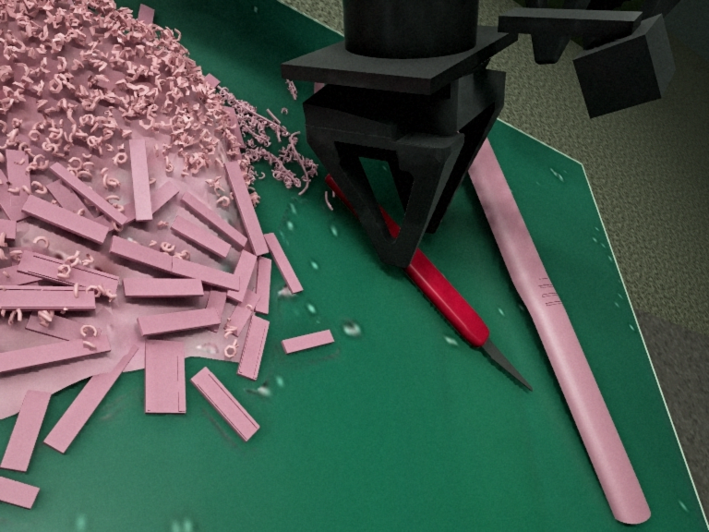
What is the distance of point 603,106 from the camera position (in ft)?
0.71

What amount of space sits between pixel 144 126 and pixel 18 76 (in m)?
0.05

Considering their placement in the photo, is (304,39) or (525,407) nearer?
(525,407)

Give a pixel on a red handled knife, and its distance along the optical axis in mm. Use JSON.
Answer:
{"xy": [470, 322], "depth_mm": 313}

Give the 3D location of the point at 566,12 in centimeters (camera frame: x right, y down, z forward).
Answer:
(8.0, -9.6, 22.9)

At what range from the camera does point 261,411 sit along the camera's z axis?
0.753ft

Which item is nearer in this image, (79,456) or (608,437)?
(79,456)

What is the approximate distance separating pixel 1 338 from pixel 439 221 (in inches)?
8.27

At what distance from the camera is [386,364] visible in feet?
0.91

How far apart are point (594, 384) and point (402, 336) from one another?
12.6 centimetres

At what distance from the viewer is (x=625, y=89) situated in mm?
209

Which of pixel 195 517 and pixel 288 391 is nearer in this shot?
pixel 195 517

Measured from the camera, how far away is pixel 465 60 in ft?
0.77

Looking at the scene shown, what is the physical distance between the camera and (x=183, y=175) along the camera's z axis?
0.24 metres

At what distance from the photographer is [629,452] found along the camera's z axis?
34.9cm

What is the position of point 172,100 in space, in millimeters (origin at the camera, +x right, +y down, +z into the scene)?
(-75, -68, 246)

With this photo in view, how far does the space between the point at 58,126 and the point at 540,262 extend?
0.876 ft

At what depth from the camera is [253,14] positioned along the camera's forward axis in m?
0.35
